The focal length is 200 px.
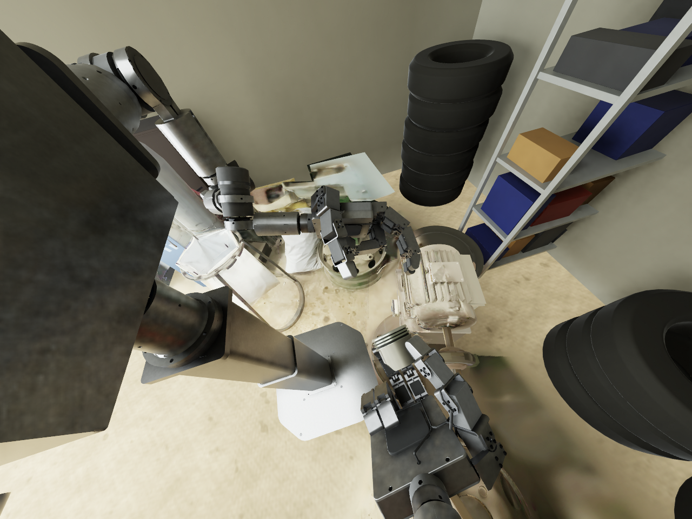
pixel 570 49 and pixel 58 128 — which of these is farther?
pixel 570 49

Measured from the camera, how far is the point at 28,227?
16.9cm

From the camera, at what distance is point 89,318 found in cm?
18.9

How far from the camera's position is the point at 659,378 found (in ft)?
2.826

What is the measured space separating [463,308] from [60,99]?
2.293 ft

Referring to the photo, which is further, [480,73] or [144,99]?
[480,73]

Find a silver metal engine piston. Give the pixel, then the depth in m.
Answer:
(394, 351), 0.322 m

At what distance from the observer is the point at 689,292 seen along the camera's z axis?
1022 millimetres

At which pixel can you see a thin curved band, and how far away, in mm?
(286,326), 1863 mm

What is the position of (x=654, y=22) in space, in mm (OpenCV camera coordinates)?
(1259, -964, 829)

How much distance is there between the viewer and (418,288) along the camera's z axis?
53.5cm

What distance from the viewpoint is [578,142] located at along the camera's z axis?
127.3 cm

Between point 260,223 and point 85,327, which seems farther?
point 260,223

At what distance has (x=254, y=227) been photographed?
422mm

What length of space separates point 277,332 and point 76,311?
0.511 meters

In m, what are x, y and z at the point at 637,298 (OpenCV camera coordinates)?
(1.508, 0.200, 1.051)

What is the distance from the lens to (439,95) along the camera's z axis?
5.055ft

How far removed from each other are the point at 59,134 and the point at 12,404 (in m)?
0.251

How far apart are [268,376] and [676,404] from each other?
5.232ft
